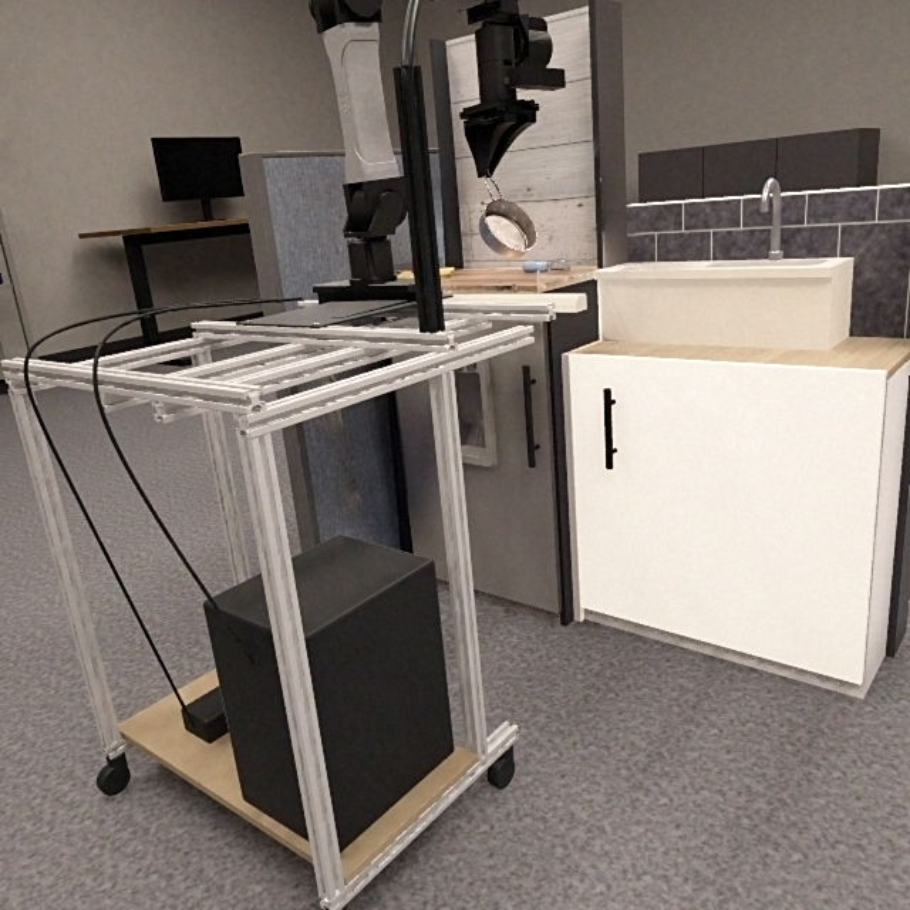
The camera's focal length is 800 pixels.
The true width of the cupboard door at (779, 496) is 0.5 m.
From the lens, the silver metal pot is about 1.3 m away.
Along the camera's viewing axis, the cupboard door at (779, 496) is 1.1 m out.
